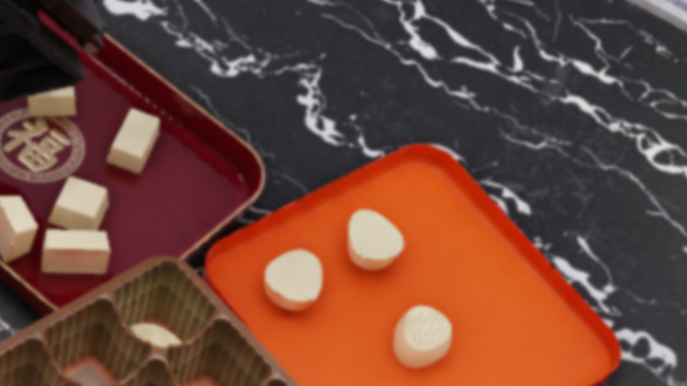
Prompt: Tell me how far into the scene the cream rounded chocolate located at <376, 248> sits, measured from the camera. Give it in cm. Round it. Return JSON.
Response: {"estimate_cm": 98}

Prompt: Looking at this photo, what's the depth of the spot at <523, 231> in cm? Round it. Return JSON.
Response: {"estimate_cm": 104}

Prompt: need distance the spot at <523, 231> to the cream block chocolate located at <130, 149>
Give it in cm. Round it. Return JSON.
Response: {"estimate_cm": 24}

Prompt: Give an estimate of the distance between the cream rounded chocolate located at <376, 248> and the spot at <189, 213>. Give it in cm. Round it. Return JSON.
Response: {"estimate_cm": 11}

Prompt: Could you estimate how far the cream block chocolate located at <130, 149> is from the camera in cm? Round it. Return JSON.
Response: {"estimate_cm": 98}

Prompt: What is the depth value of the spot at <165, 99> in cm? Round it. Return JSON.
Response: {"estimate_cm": 102}

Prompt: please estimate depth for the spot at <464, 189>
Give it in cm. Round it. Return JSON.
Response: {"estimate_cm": 104}

